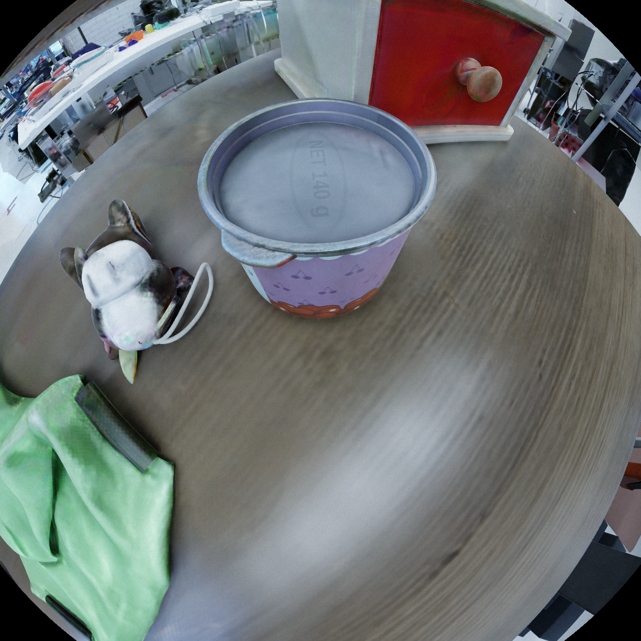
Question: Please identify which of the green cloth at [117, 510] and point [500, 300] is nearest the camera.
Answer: green cloth at [117, 510]

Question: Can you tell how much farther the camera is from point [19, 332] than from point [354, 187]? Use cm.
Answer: 3.5

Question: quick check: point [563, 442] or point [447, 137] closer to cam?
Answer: point [563, 442]

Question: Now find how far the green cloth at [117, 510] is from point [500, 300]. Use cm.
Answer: 19.4

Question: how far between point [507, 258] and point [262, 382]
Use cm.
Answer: 13.2

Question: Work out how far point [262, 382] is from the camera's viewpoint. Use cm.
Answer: 10.2

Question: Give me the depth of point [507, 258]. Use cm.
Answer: 11.8

